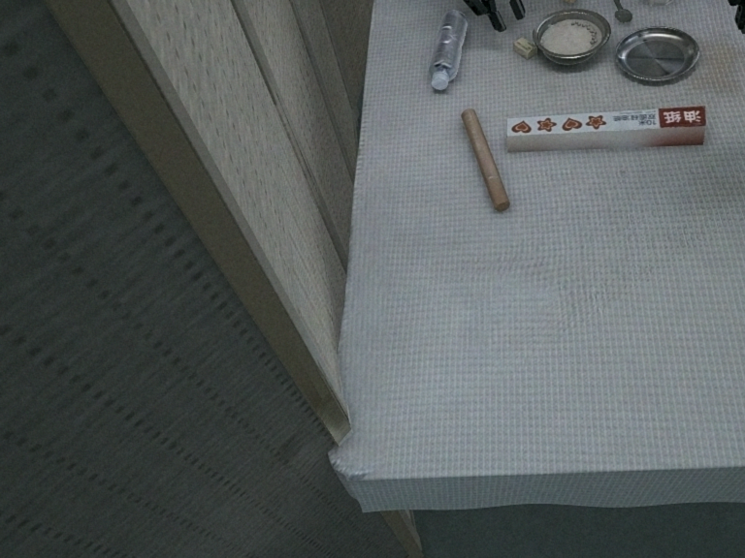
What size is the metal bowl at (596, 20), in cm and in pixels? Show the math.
Actual size: about 12.7 cm
Opposite edges: (547, 57), (593, 11)
Size in pixels = sqrt((593 - 547)^2 + (57 - 11)^2) = 65 px
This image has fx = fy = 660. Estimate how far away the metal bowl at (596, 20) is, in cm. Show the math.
Depth = focal length * actual size / size in pixels = 660 * 12.7 / 65 = 129.0 cm
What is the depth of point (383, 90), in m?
1.282
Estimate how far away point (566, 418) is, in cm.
87.6
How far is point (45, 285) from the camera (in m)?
0.468
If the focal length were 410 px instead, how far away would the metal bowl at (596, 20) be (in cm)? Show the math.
Depth = focal length * actual size / size in pixels = 410 * 12.7 / 65 = 80.1 cm
